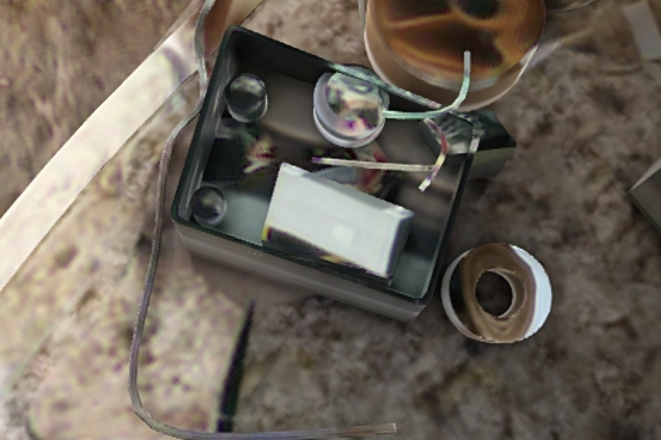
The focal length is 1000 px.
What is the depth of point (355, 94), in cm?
53.1
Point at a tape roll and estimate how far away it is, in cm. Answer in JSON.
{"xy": [463, 314], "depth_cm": 52.6}
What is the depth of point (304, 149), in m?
0.552
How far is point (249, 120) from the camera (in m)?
0.556
